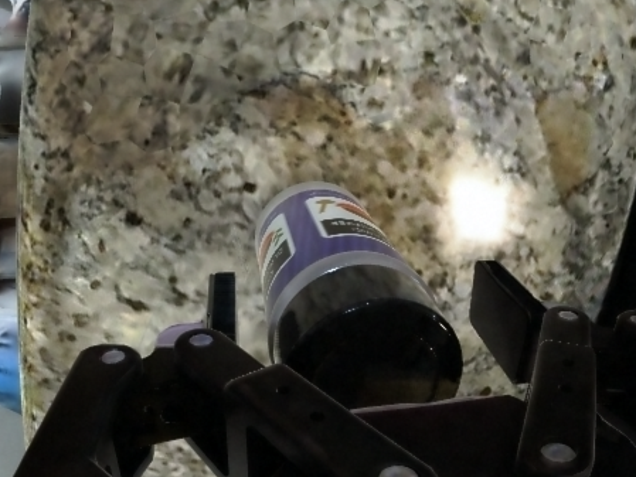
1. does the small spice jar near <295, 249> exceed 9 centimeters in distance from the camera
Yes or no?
Yes
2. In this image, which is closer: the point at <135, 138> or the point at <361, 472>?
The point at <361, 472>
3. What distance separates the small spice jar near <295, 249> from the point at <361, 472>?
Approximately 9.3 centimeters
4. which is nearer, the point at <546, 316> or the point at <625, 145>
The point at <546, 316>
